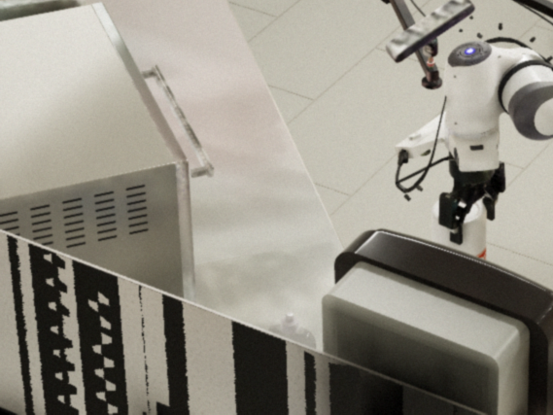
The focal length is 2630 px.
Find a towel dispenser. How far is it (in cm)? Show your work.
Location: (466, 349)
Edge pixels: (429, 391), (480, 257)
Span in the image = √((480 - 429)² + (391 - 257)²) = 143 px
Actual span ≈ 20.6 cm
Depth = focal length · actual span / span in the image = 2630 · 20.6 / 143 = 378.9 cm
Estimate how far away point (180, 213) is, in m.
4.400
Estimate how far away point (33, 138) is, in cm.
441.0
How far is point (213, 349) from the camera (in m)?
3.831
